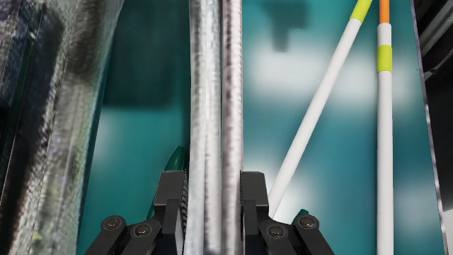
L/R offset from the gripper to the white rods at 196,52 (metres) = left: 0.008
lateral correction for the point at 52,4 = left
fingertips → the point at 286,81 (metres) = 0.106
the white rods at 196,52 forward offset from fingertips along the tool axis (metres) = 0.043
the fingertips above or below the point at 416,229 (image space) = above
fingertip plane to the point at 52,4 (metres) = 0.082
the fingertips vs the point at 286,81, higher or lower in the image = lower
